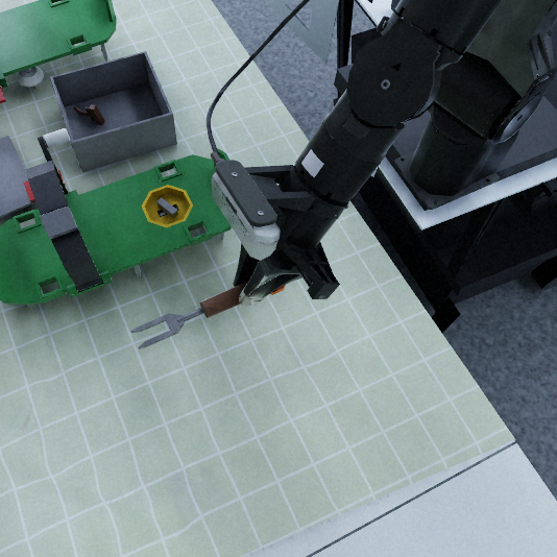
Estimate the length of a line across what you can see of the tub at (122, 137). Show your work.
True size ≈ 12.6 cm
Opposite edges: (64, 125), (165, 95)
Apparent size = √((165 - 64)² + (125 - 95)²) = 105 px
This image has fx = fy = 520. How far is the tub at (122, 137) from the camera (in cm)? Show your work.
Distance = focal length · true size / apparent size = 520 · 12.6 / 105 = 62.4 cm
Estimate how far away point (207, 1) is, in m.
0.765
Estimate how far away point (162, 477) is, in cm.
50.0
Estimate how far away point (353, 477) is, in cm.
49.7
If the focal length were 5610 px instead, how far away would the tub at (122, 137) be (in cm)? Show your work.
Distance = focal length · true size / apparent size = 5610 · 12.6 / 105 = 673.2 cm
